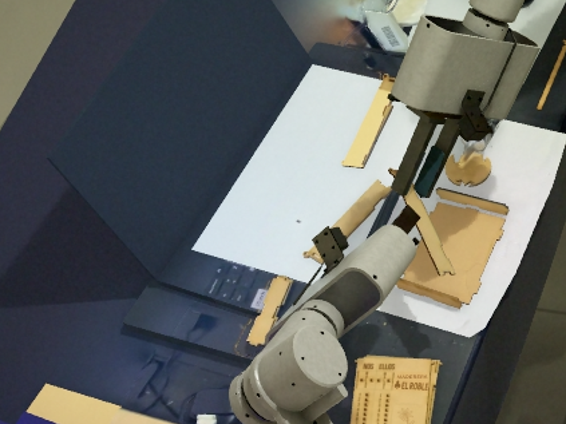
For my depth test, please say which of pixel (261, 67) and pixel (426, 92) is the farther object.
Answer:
Pixel (261, 67).
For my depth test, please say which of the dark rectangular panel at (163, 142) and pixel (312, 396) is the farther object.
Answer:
The dark rectangular panel at (163, 142).
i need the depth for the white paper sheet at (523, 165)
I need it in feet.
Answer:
6.4 feet.
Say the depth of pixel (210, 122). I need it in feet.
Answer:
6.4 feet.
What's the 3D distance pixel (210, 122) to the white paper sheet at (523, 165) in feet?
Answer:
1.2 feet.
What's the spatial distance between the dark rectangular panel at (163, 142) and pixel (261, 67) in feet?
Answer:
0.6 feet.
